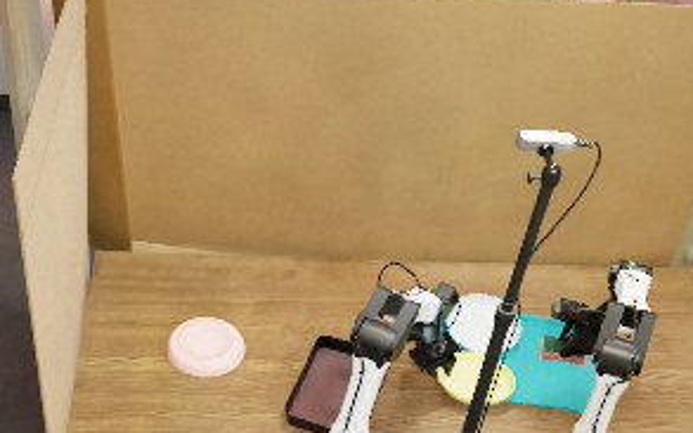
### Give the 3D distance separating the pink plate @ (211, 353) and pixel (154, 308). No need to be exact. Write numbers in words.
Twenty-two centimetres.

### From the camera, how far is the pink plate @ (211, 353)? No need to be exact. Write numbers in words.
Two hundred thirty-nine centimetres.

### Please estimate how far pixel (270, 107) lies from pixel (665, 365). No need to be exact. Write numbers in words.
One hundred fifteen centimetres.

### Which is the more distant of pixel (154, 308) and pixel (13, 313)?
Pixel (13, 313).

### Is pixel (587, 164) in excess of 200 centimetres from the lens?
Yes.

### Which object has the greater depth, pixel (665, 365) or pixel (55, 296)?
Pixel (665, 365).

